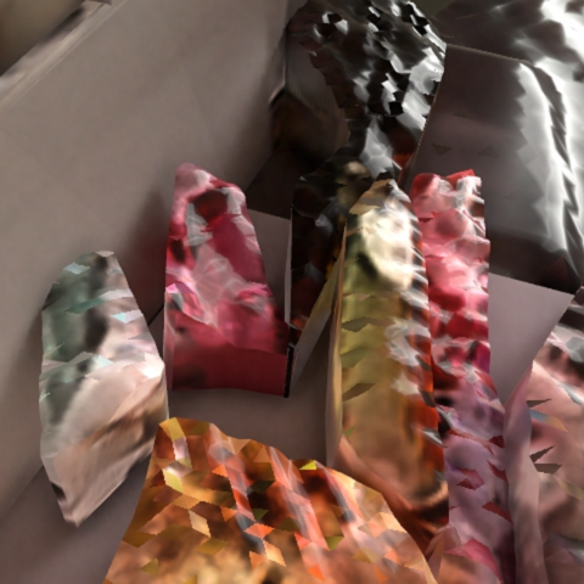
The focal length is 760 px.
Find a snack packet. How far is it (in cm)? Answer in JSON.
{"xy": [88, 436], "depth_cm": 20.7}
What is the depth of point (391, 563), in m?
0.184
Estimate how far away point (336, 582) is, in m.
0.178
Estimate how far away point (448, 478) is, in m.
0.223
